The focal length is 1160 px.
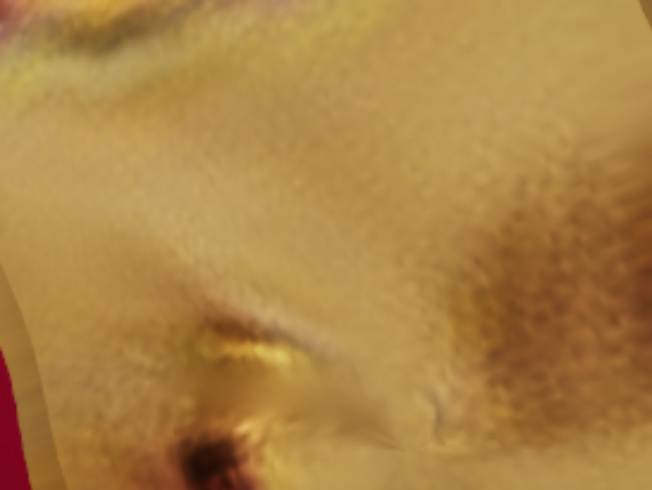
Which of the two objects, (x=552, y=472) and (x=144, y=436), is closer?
(x=552, y=472)

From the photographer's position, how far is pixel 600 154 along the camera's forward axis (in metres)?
0.126

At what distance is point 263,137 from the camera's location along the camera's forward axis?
5.90 inches

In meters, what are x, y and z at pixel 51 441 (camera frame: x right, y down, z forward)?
(-0.047, 0.034, 0.198)

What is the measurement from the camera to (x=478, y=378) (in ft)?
0.449

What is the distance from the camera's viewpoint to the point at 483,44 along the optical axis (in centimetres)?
13.1

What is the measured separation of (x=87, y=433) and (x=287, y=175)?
53mm

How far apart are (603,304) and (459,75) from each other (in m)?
0.031

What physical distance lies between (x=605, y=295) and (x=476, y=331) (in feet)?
0.053

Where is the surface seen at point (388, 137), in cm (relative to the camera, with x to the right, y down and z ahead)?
(0.7, -1.3, 13.9)

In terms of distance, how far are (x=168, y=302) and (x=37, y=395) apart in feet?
0.155

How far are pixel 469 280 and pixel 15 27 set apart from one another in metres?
0.080

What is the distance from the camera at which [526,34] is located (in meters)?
0.129

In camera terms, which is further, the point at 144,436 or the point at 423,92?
the point at 144,436

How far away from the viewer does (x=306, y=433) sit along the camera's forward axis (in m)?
0.149

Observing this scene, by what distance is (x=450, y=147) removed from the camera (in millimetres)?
135

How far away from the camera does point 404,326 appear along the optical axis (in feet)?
0.464

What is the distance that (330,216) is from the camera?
14.5 centimetres

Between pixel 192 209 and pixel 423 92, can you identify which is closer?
pixel 423 92

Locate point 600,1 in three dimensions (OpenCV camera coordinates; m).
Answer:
(0.029, -0.026, 0.126)

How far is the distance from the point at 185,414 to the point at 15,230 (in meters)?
0.041
